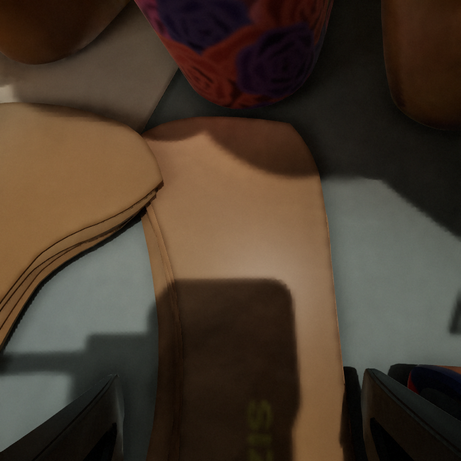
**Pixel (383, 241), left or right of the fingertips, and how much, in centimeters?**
5.3 centimeters to the right

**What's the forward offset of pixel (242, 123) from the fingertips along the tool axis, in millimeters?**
55 millimeters

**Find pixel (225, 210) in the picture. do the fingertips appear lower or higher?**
lower

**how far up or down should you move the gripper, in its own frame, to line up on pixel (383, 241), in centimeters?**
3.3 centimeters up

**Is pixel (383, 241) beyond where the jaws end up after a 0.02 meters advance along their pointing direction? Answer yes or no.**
yes

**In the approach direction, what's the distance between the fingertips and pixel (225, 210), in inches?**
1.4 inches

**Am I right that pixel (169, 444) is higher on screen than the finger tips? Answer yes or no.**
no

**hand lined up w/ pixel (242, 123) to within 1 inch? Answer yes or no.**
no

